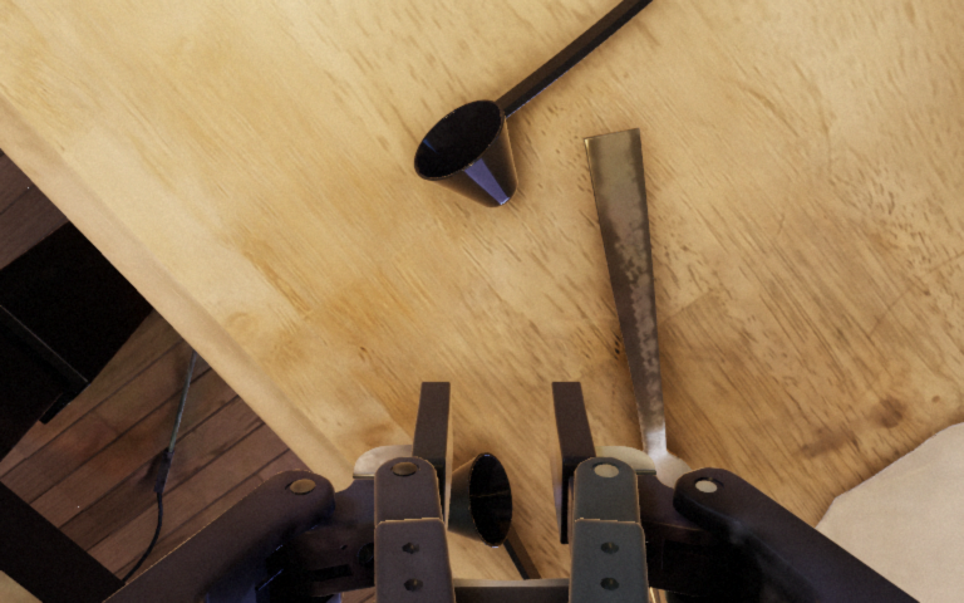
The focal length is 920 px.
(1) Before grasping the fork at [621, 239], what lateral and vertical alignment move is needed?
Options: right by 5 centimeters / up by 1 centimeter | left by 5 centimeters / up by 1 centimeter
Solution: right by 5 centimeters / up by 1 centimeter
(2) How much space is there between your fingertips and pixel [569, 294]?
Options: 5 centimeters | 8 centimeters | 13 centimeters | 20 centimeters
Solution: 13 centimeters
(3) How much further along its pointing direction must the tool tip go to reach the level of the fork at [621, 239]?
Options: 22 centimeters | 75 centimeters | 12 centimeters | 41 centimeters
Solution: 12 centimeters
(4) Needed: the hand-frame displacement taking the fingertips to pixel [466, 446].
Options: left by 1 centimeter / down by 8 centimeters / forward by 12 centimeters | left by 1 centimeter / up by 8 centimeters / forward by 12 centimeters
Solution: left by 1 centimeter / down by 8 centimeters / forward by 12 centimeters
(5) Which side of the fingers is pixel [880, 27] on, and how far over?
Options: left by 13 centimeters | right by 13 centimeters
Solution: right by 13 centimeters
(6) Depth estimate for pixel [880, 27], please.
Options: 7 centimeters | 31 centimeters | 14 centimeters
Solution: 31 centimeters
